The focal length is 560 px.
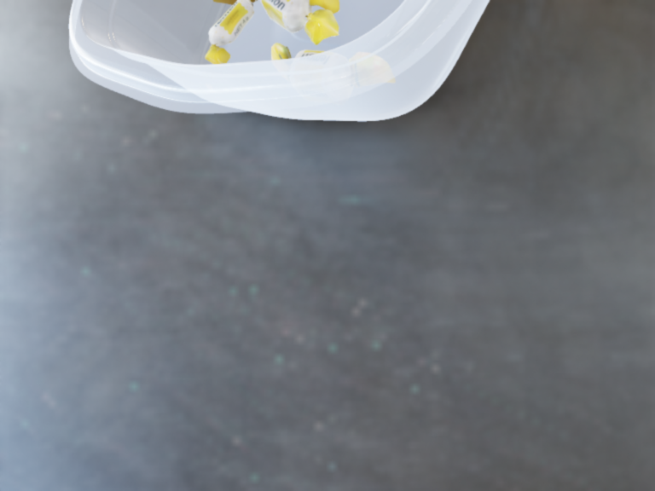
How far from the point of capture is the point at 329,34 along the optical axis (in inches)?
8.66

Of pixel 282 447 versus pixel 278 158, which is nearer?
pixel 282 447

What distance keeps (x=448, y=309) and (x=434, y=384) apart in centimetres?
2.2

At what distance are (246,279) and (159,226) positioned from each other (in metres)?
0.06

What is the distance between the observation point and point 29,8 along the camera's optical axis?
1.199ft

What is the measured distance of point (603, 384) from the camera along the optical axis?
14.5 centimetres

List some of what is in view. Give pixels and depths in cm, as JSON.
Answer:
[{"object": "sweet", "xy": [325, 24], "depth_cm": 22.2}]

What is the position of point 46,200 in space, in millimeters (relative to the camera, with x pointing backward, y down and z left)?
(-283, -23, 142)

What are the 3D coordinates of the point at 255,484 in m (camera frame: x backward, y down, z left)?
(-0.179, 0.076, 0.023)

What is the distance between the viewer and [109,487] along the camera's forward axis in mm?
205

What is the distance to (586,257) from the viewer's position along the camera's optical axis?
0.517ft

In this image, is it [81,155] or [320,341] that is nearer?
[320,341]

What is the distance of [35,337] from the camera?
25.2cm

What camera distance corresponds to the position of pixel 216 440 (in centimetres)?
19.1

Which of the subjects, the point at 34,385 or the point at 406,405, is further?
the point at 34,385

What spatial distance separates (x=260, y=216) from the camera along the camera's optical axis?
21.6cm

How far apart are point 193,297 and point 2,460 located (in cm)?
11.0

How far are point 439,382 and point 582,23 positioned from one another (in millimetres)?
124
